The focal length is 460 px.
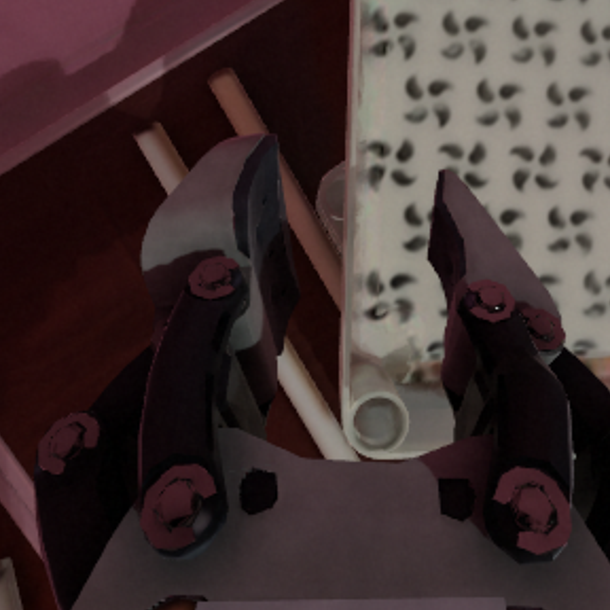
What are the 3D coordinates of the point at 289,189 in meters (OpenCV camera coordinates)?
(-0.008, -0.063, 0.242)

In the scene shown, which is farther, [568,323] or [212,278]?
[568,323]

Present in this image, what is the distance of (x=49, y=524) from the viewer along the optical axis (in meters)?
0.08

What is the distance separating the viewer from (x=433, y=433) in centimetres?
15.1

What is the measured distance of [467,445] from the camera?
68mm

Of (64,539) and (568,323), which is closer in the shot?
(64,539)

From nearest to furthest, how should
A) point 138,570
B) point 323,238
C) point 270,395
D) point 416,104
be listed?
point 138,570, point 270,395, point 416,104, point 323,238

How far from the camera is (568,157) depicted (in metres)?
0.15

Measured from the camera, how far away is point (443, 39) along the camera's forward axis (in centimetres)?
14.6

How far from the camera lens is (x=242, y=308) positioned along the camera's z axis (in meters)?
0.08

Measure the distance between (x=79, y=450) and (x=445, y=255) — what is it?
80 mm

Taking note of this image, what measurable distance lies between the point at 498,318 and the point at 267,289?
0.06m

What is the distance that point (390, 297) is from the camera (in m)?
0.16

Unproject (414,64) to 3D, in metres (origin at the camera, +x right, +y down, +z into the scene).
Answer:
(0.039, -0.086, 0.148)

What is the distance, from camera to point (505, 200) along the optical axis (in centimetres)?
15.6

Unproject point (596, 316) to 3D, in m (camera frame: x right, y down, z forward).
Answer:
(0.107, 0.004, 0.163)

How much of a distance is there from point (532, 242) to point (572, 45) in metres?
0.08

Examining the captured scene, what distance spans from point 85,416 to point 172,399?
0.02 m

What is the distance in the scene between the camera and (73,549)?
74 millimetres

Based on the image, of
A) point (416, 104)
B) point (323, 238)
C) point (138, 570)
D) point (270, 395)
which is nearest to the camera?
point (138, 570)

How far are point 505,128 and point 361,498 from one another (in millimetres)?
139

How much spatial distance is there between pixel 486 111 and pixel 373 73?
43mm

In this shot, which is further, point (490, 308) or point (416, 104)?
point (416, 104)
